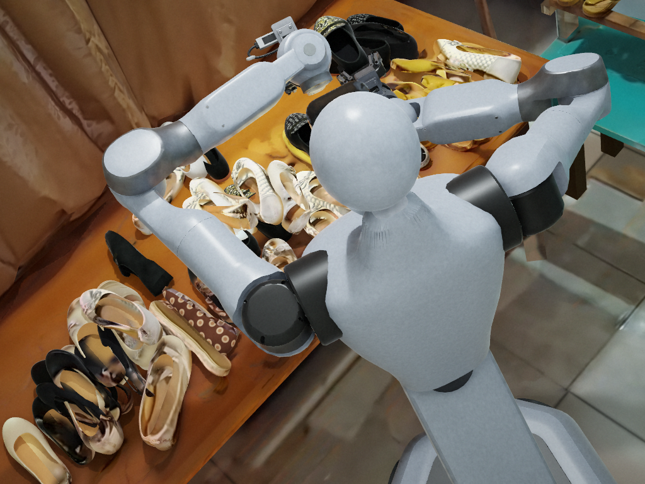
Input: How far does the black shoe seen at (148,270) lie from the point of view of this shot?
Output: 196 cm
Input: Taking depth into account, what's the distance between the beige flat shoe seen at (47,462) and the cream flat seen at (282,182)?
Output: 80 cm
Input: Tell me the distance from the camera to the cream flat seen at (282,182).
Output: 203 cm
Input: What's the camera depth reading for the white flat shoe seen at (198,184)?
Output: 204 cm
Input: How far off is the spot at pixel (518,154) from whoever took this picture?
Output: 127 cm
